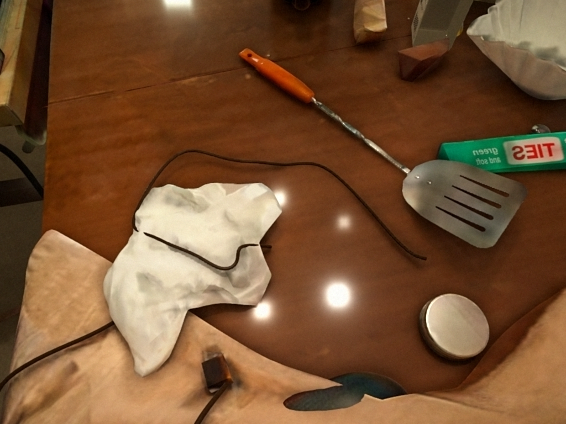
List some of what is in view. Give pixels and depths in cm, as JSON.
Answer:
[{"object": "round metal lid", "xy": [443, 326], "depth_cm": 24.0}, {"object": "light wooden block", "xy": [374, 14], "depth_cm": 38.7}, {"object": "brown block", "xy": [411, 57], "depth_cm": 36.1}, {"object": "dark computer mouse", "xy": [381, 391], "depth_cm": 20.7}, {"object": "white cloth", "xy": [145, 320], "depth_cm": 23.1}, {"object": "slotted metal spatula", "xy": [419, 183], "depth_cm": 30.4}]

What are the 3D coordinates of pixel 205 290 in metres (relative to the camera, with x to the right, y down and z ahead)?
(-0.053, 0.054, 0.245)

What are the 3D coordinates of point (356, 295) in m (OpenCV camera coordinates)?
(0.054, 0.062, 0.264)

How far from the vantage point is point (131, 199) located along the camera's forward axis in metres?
0.304

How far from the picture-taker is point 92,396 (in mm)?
223

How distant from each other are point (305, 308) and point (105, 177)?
0.209 m

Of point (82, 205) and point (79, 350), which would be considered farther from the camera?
point (82, 205)

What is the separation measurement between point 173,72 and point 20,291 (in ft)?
3.330

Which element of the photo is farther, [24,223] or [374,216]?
[24,223]

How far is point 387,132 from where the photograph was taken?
1.117 feet

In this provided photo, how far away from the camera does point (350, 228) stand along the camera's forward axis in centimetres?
29.1

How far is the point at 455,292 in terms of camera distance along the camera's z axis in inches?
10.44

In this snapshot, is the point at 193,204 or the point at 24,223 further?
the point at 24,223

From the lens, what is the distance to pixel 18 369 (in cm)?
23.0

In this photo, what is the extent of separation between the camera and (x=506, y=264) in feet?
0.905

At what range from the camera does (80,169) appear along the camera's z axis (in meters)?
0.320

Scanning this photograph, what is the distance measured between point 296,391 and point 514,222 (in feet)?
0.733

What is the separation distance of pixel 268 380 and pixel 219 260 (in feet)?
0.281
